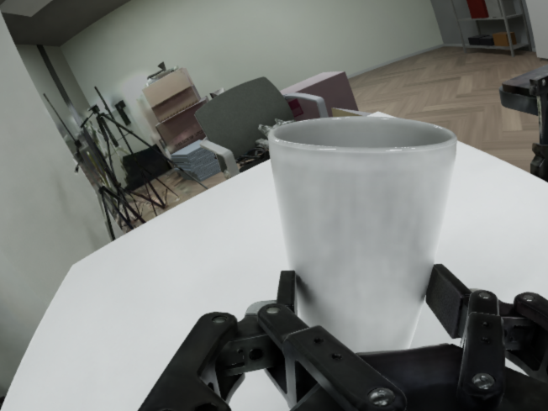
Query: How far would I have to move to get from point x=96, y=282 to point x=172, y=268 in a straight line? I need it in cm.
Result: roughly 21.0 cm
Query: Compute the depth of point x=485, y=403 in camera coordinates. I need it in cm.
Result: Around 5.4 cm.
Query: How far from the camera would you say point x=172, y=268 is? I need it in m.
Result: About 0.466 m from the camera.
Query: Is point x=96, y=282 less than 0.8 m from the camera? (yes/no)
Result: Yes.
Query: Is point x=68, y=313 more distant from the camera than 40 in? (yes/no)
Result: No.
